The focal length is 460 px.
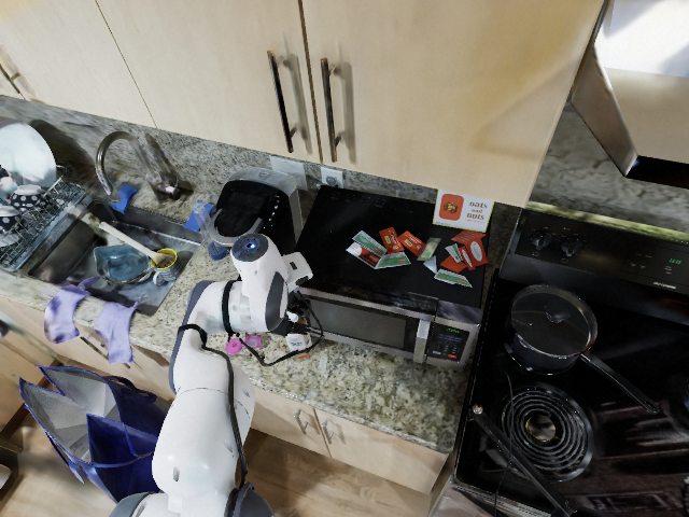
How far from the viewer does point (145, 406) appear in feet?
4.028

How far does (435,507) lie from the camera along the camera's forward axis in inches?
54.36

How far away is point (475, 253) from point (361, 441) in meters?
0.735

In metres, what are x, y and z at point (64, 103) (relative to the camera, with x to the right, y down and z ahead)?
(-0.661, -0.364, 1.084)

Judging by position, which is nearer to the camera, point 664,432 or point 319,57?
point 319,57

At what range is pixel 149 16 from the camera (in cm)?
79.2

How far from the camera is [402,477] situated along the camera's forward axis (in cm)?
168.3

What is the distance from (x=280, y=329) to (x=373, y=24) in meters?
0.585

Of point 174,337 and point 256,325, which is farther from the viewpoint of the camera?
point 174,337

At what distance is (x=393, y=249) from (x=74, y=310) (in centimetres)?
103.5

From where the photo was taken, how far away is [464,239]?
1.153 metres

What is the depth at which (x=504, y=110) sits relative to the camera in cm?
69.1

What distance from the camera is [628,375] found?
1.166m

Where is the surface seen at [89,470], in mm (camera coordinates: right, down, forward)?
(-575, 477, 1038)

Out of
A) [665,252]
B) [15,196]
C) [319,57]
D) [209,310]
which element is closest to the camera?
[319,57]

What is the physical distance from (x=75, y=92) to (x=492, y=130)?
0.907 m

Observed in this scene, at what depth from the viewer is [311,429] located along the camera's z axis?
1.580 meters

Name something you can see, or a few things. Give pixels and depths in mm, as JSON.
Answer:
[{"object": "glass pot lid", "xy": [536, 323], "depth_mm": 1132}, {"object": "sachet", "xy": [480, 256], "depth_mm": 1117}, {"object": "dish rack", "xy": [67, 201], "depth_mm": 1732}, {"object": "blue bag", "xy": [92, 425], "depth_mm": 1108}]
